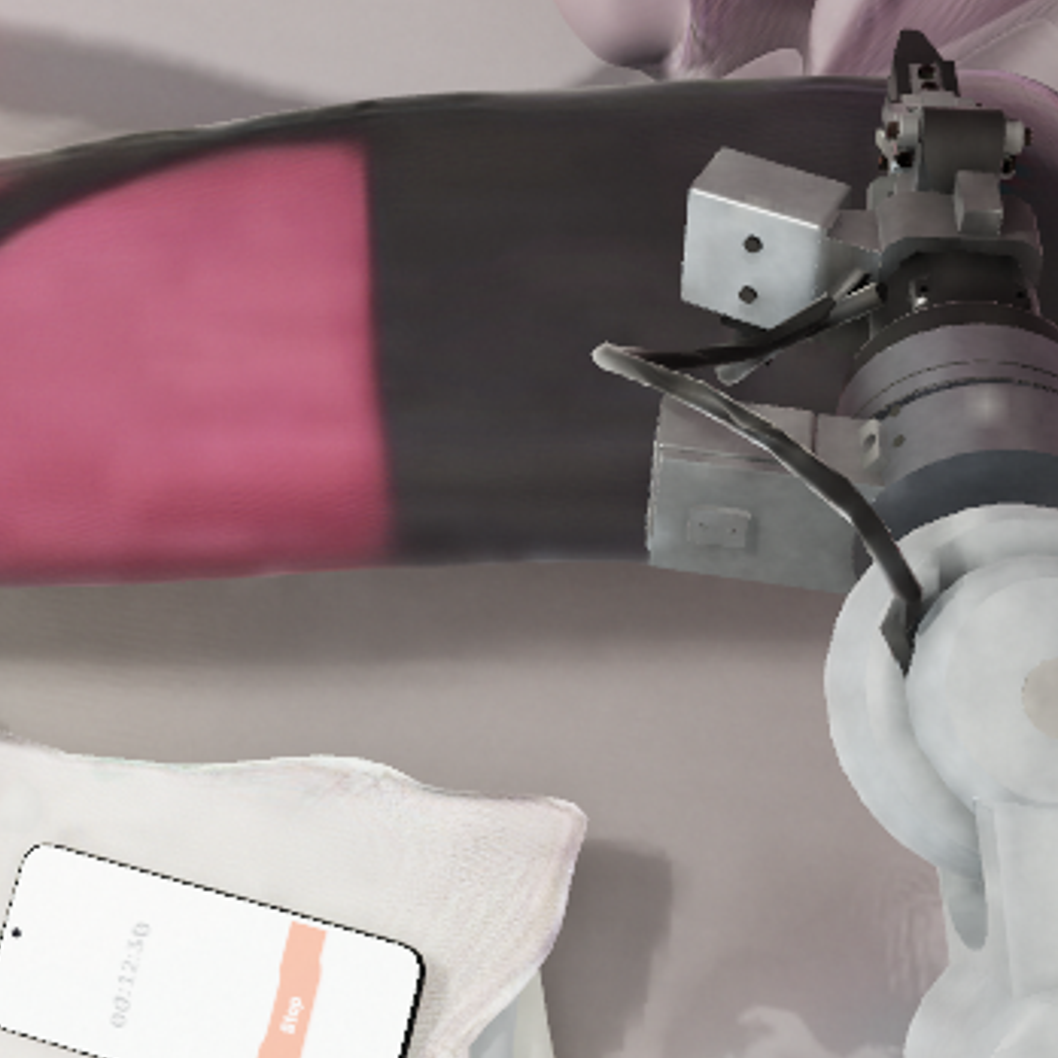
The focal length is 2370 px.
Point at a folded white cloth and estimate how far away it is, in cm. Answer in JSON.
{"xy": [442, 883], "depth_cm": 90.1}
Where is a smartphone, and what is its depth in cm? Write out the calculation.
Pixel: (281, 1026)
Opposite edges: (0, 930), (410, 1047)
Span in the image = sqrt((410 - 0)^2 + (1047 - 930)^2) = 426 px
True span ≈ 16.0 cm
Distance from the camera = focal length * true span / span in the image = 2370 * 16.0 / 426 = 89.0 cm
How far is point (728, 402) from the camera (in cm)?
55.8
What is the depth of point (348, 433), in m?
0.859
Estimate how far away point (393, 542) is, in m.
0.883
